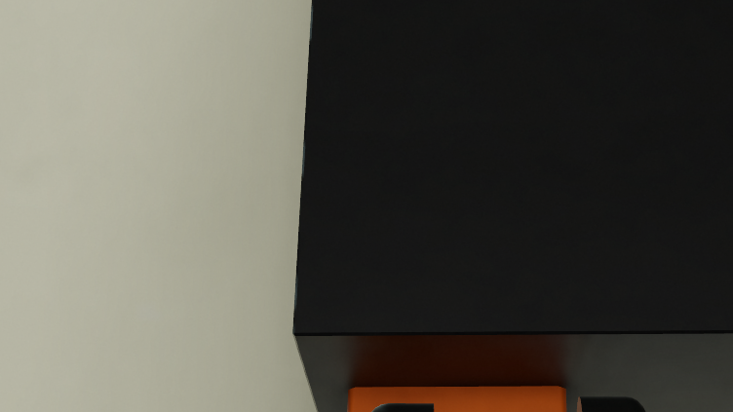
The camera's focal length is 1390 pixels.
The surface at (x=626, y=112) from the surface at (x=380, y=342), distance, in inches?
Answer: 1.7
What depth does the camera see the surface at (x=626, y=112) at, in inches?
Answer: 6.8
the surface at (x=494, y=391) further than 4 inches from cam
True or false?
Answer: true
Estimate the distance between the camera and the surface at (x=592, y=178). [inches]
Answer: 6.7
how far away is the surface at (x=16, y=336) from the surface at (x=206, y=170)
[inches]
Answer: 2.0
